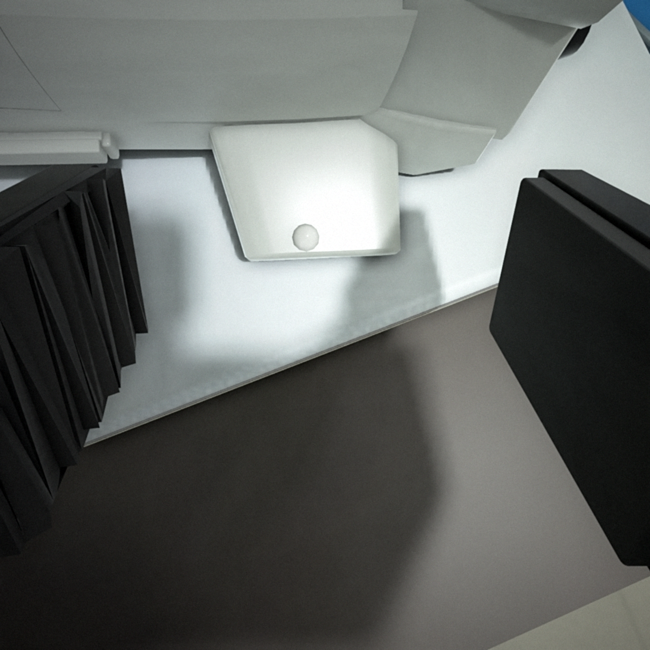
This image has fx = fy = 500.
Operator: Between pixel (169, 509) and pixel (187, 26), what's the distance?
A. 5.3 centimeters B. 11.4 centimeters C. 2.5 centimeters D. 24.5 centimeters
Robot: B
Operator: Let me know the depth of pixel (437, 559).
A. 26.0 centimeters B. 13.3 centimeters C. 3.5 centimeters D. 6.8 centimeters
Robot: B
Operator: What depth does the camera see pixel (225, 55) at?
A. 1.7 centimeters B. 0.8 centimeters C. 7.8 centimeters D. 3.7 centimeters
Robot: C
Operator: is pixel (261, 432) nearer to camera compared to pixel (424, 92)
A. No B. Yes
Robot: A
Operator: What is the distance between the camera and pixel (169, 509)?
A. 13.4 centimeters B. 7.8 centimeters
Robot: A
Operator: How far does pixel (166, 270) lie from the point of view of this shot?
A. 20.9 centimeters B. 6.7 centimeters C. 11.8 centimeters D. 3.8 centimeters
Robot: C
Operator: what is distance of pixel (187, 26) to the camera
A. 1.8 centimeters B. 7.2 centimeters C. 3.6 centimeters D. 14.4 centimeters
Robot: B
